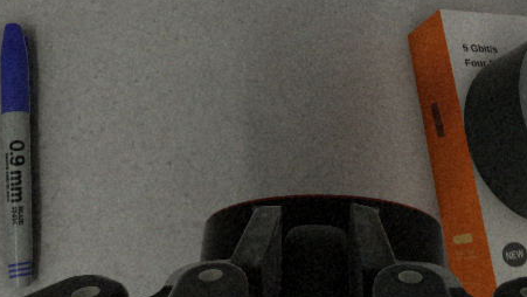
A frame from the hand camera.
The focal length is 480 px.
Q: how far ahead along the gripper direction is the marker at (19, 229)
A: 10 cm
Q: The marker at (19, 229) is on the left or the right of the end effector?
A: Left
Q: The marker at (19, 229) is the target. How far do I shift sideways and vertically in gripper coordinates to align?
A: Left 14 cm / down 3 cm
